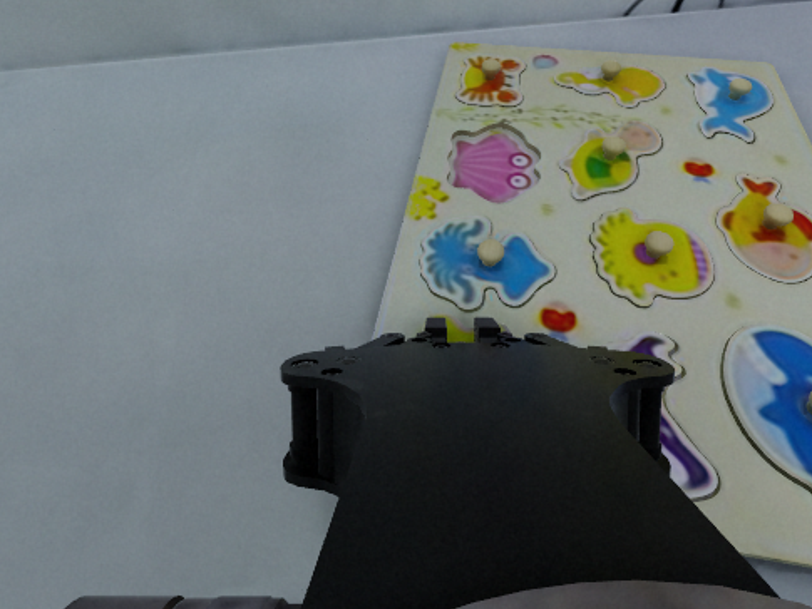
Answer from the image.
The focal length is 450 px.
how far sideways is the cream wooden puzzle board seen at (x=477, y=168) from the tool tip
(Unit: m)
right: 0.015 m
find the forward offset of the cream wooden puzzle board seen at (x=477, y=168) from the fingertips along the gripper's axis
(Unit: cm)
9.4 cm
